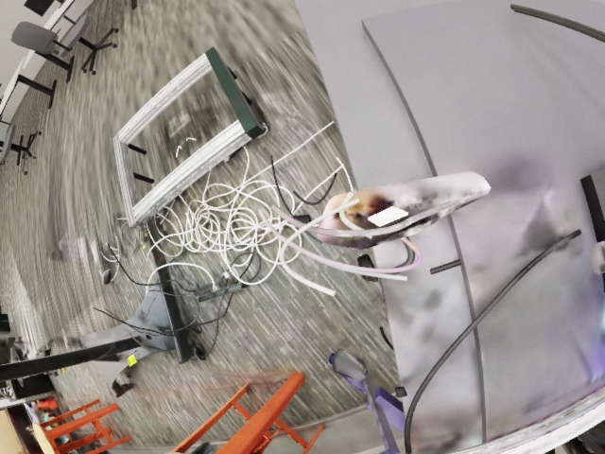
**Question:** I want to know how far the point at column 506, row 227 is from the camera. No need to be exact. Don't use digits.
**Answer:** Eighteen centimetres.

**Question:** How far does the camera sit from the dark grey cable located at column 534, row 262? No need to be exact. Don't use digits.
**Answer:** Sixteen centimetres.

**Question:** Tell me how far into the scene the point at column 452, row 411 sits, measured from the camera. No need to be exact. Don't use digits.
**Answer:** Nineteen centimetres.

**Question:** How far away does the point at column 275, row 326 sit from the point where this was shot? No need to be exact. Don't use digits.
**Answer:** One hundred twelve centimetres.

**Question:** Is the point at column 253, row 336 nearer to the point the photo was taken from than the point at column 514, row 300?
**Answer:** No.

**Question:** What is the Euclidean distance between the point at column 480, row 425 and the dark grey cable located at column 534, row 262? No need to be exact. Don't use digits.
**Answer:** Sixteen centimetres.

